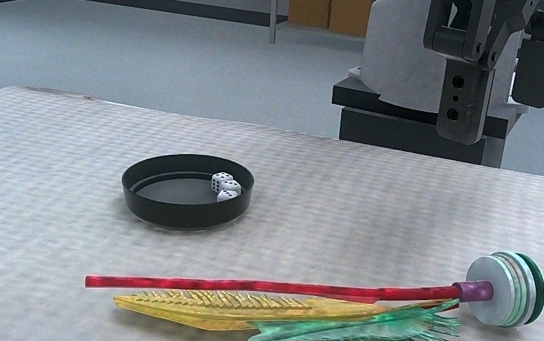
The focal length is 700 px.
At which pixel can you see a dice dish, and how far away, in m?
(170, 205), 0.404 m

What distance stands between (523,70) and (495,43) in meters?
0.101

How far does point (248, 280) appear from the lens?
29.7cm

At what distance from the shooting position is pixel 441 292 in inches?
12.66

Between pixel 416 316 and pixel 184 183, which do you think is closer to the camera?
pixel 416 316

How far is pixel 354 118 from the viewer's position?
2.203 ft

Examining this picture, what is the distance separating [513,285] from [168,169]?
246mm

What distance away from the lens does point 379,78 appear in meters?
0.667

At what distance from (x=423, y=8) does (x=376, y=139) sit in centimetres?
13.0

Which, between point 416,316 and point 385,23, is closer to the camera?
point 416,316

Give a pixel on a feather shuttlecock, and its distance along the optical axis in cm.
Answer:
(510, 285), 32.0 cm

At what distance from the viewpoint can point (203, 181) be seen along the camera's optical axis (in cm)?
47.6

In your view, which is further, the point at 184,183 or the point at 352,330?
the point at 184,183

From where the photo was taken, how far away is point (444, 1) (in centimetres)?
30.1

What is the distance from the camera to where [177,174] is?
0.477 m

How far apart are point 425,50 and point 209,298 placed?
37.6cm

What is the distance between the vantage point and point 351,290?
30.7 centimetres

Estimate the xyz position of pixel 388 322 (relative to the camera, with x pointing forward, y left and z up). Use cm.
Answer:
(30.4, -5.1, -6.6)

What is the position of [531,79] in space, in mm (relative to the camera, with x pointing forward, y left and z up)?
(396, -150, 52)
